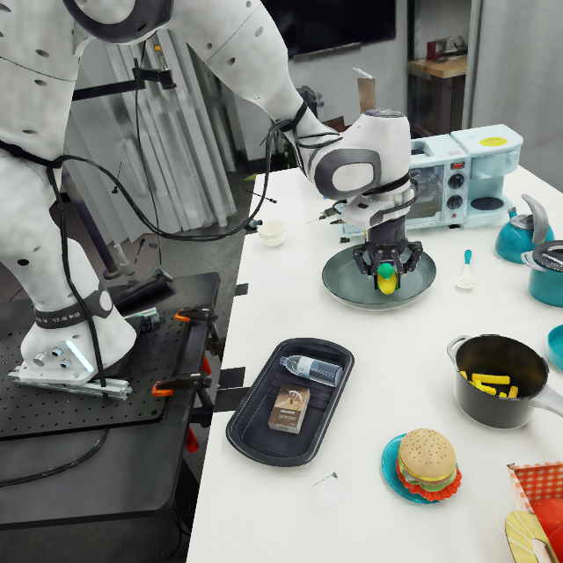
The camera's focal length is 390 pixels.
From the lens, the white bowl seen at (273, 228) is about one thousand one hundred fifty-six millimetres away.
Between the teal kettle seen at (519, 240) and the black pot seen at (529, 364), the one lying at greater depth is the teal kettle.
The actual distance between the black pot seen at (529, 364) and the teal kettle seen at (519, 240) is close to three hundred seventy millimetres.
From the look of it, point (397, 529) is four hundred seventy-nine millimetres from the camera.
Along the camera's viewing axis, point (552, 458) is five hundred thirteen millimetres out.
Measured from the camera, the closer of point (543, 314) and point (255, 24) is point (255, 24).
The actual distance between point (552, 458) and point (239, 433) is close to four hundred forty-two millimetres.
